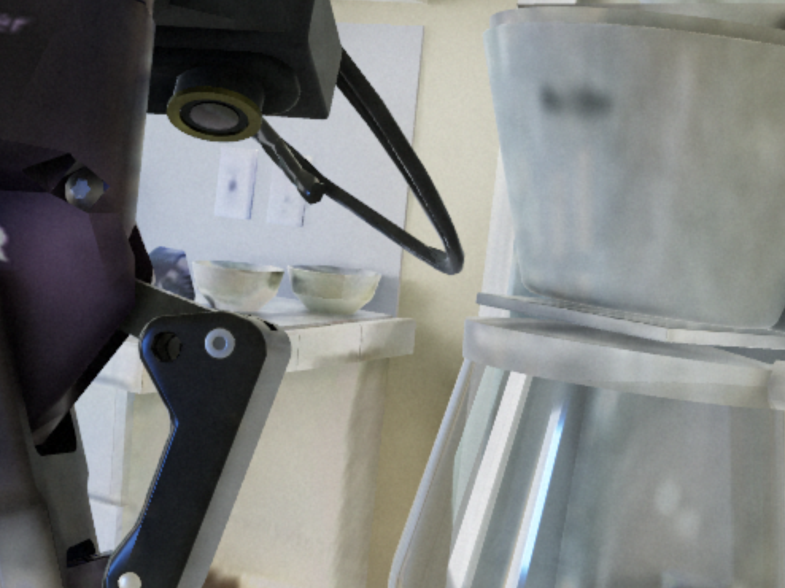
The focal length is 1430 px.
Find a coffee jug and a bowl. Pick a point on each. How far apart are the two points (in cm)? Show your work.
Coffee jug: pixel (649, 479), depth ~ 46.4 cm
Bowl: pixel (210, 280), depth ~ 202.0 cm
Difference in the image plane ~ 40.9 cm
Depth difference = 202.0 - 46.4 = 155.6 cm
Distance = sqrt(difference in the image plane**2 + depth difference**2) = sqrt(40.9**2 + 155.6**2) = 160.9 cm
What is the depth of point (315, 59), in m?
0.339
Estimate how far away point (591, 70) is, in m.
0.444
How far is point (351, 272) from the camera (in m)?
2.218
